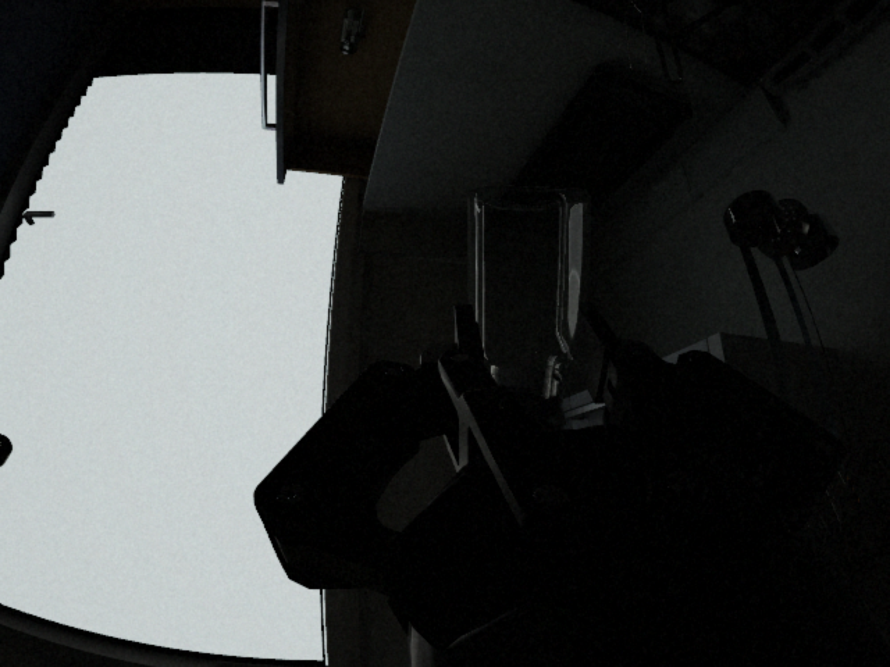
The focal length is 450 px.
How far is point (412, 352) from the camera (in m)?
1.001
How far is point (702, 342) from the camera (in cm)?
44.1
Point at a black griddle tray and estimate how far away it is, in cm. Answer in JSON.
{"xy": [608, 143], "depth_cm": 79.5}
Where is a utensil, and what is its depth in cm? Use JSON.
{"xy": [755, 235], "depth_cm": 39.9}
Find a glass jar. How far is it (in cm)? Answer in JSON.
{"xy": [526, 242], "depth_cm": 13.9}
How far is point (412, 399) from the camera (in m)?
0.117
